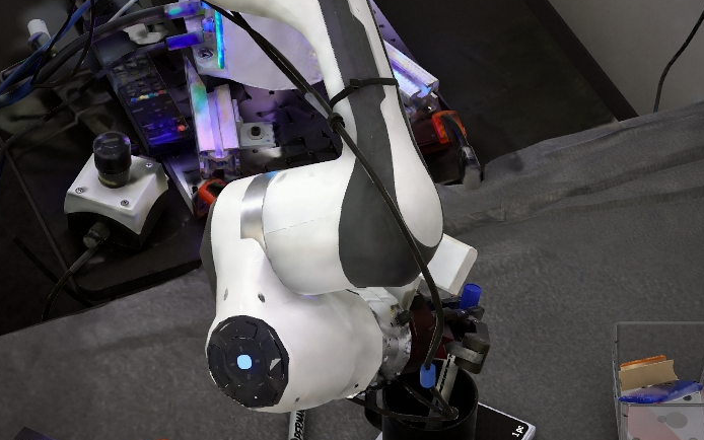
Estimate how far from the lens the stop button at (100, 196) is. Give it in m. Tell me briefly.

Approximately 2.29 metres.

What's the depth of the black remote control at (137, 71) in this frame? Give it in m. Answer in a sentence.

That's 2.46 metres.

Camera distance of the point at (120, 40)? Give it in m. Tell me briefly.

Somewhere near 2.50 metres.

